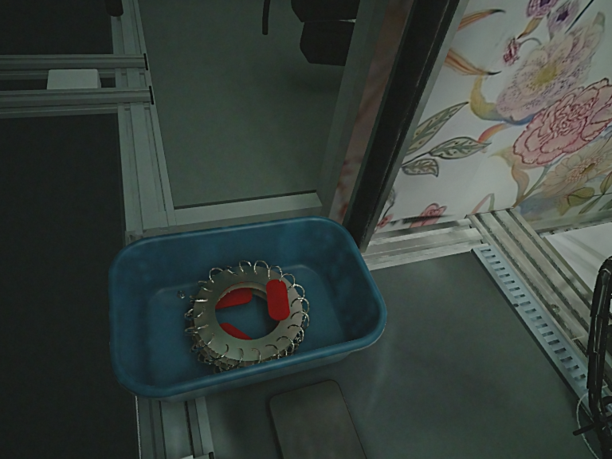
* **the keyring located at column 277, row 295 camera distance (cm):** 43.3
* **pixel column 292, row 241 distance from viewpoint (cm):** 47.6
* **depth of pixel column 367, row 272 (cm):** 42.5
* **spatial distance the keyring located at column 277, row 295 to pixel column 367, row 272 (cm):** 9.7
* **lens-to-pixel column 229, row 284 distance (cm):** 43.5
